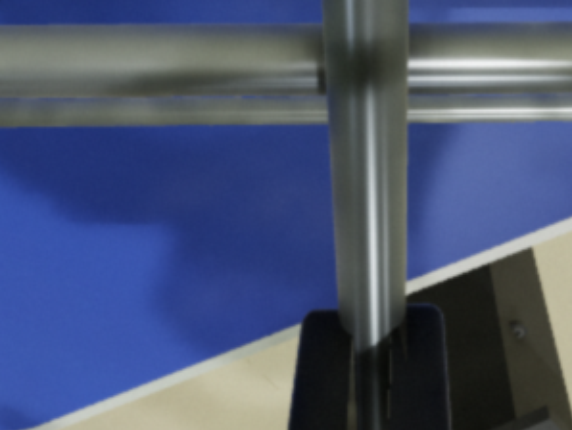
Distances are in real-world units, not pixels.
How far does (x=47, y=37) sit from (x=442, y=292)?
29.76 inches

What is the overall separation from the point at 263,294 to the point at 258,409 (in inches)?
50.49

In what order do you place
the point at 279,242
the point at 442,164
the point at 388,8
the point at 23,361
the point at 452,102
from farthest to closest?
the point at 23,361 > the point at 279,242 > the point at 442,164 > the point at 452,102 > the point at 388,8

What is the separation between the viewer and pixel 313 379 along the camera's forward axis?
0.319ft

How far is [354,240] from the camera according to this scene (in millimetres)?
92

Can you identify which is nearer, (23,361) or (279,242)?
(279,242)

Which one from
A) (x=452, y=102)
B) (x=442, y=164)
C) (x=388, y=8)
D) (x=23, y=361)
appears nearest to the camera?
(x=388, y=8)

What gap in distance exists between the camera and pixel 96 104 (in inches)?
10.12

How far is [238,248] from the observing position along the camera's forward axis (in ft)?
1.611

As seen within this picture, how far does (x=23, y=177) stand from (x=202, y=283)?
0.116 metres

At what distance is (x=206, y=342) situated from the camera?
54.3 centimetres

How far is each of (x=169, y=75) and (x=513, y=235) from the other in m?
0.401

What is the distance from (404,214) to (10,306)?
1.575 feet

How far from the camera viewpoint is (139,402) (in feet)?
5.746

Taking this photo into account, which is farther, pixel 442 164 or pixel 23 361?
pixel 23 361

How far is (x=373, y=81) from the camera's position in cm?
7.9

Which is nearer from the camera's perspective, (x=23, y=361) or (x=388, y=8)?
(x=388, y=8)

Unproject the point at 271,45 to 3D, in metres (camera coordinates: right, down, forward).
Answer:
(-0.001, -0.019, 0.093)

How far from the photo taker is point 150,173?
0.463 meters

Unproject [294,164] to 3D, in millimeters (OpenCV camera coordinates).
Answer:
(5, -28, 450)

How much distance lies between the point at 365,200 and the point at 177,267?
423 mm

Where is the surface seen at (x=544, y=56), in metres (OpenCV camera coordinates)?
(0.029, -0.018, 0.090)

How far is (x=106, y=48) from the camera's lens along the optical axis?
0.311 ft
